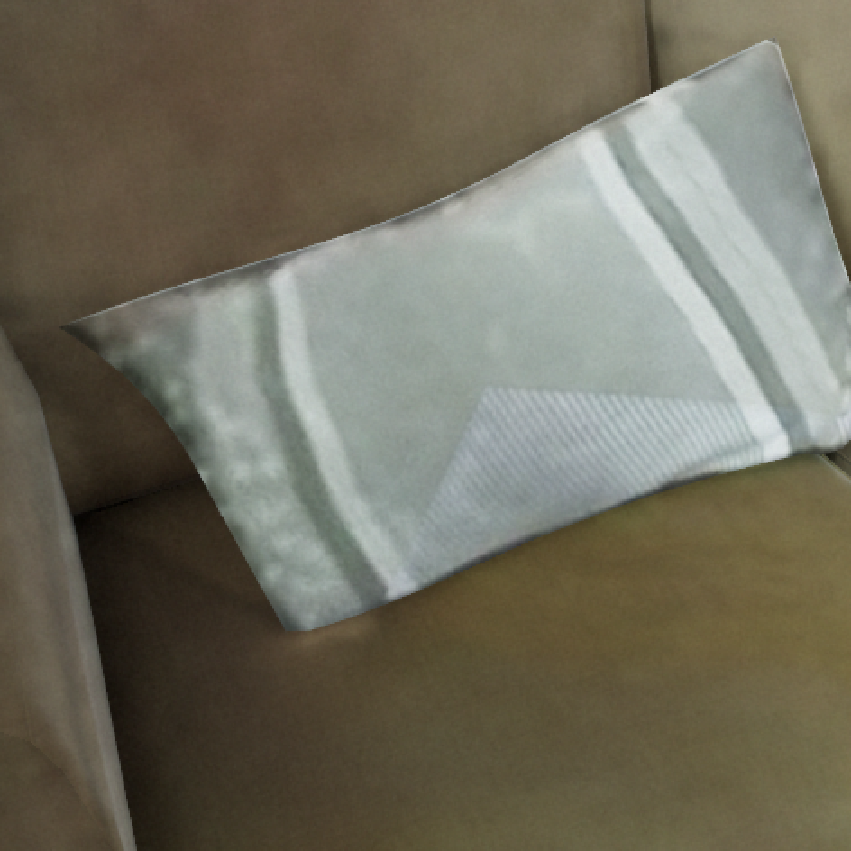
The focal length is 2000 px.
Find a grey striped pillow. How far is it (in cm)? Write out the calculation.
Position in the image: (628, 260)
Endpoints: (207, 486), (832, 232)
Size in the image = sqrt((832 - 207)^2 + (486 - 232)^2) = 675 px
Actual size ≈ 57.1 cm
Depth = focal length * actual size / size in the image = 2000 * 57.1 / 675 = 169.2 cm
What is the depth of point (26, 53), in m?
1.604
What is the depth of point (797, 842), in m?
1.232
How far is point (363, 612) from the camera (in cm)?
153.0
